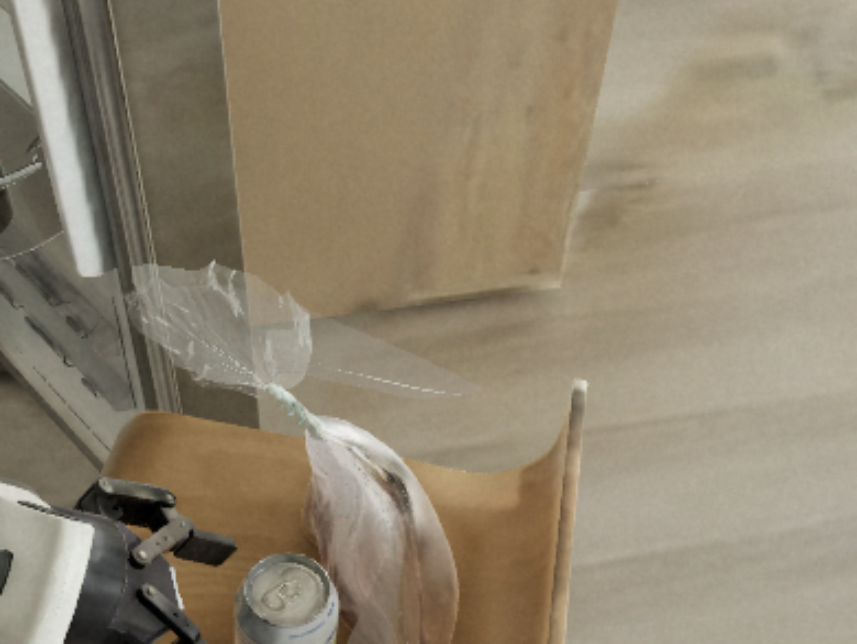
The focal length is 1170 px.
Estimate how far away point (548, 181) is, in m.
1.749
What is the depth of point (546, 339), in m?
1.861
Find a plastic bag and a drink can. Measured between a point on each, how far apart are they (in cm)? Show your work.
Plastic bag: pixel (412, 620), depth ≈ 77.9 cm
Drink can: pixel (288, 629), depth ≈ 71.3 cm
Offset in the image plane ≈ 7.6 cm
Depth offset = 77.9 − 71.3 = 6.6 cm
Distance = √(offset in the image plane² + depth offset²) = √(7.6² + 6.6²) = 10.1 cm
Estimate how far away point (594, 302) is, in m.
1.921
